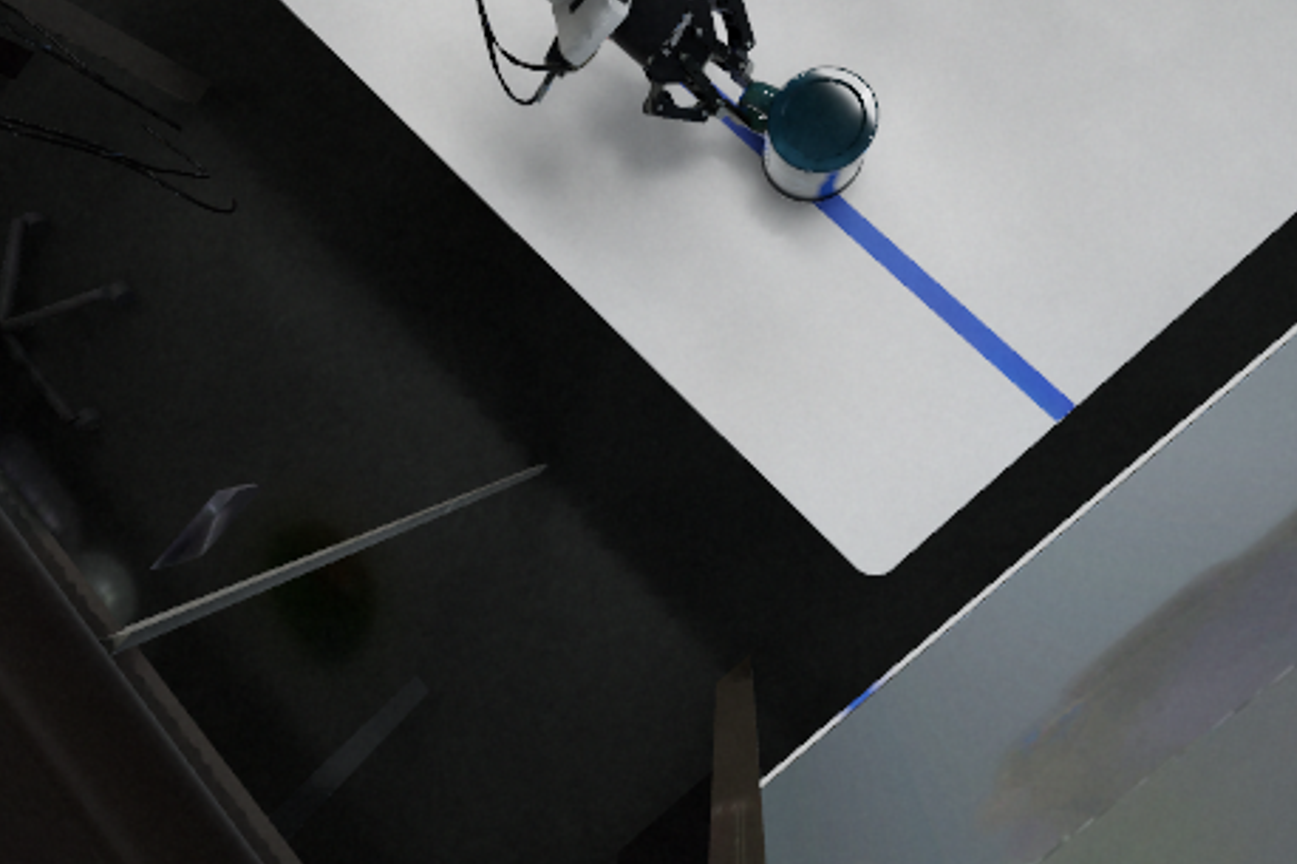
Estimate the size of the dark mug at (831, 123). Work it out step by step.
Physical size ≈ 10.9 cm
Edges: (762, 151), (877, 105)
Size in the image = √((877 − 762)² + (151 − 105)²) = 124 px
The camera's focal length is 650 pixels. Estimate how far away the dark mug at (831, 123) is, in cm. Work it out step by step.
Depth = focal length × physical size / size in the image = 650 × 10.9 / 124 = 57.1 cm
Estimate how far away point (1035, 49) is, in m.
0.631
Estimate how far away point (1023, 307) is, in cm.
63.1
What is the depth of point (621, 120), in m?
0.716
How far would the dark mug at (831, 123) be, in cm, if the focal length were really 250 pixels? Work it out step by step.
Depth = focal length × physical size / size in the image = 250 × 10.9 / 124 = 22.0 cm
